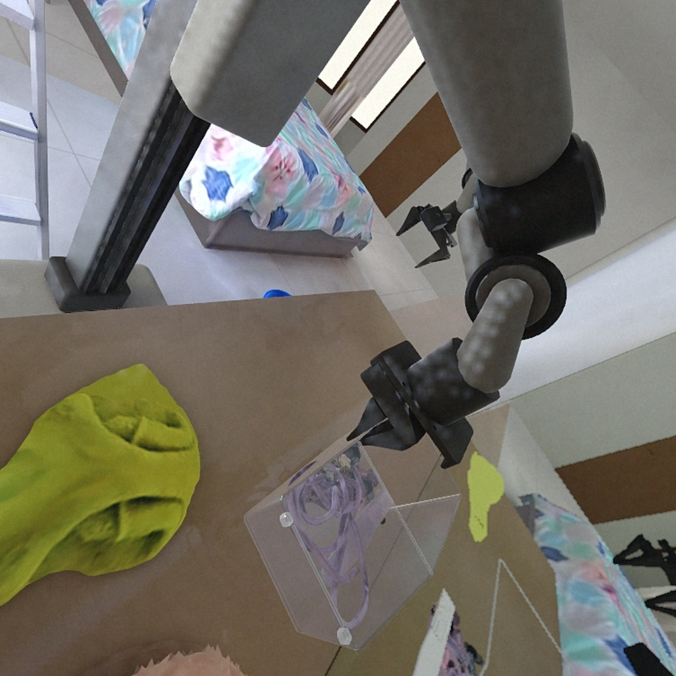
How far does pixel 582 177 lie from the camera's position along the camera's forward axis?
0.17m

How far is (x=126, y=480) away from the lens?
22.7 cm

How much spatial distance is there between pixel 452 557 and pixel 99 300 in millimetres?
1025

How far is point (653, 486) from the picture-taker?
277mm

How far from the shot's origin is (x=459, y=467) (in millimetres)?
530

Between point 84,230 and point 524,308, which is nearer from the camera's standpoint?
point 524,308

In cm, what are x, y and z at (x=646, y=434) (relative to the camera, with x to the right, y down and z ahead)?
(34.1, 10.7, 34.5)

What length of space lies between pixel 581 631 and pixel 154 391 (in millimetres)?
359

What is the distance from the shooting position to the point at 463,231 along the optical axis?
22.2 cm

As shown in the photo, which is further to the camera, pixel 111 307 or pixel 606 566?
pixel 111 307

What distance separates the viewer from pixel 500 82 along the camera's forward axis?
0.479 feet

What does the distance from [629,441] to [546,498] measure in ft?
0.38

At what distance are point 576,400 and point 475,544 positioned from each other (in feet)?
1.09

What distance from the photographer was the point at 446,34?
0.460ft

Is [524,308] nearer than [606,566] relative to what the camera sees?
Yes

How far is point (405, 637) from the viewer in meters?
0.27

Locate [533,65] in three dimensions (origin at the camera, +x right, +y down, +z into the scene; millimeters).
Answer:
(87, -122, 141)
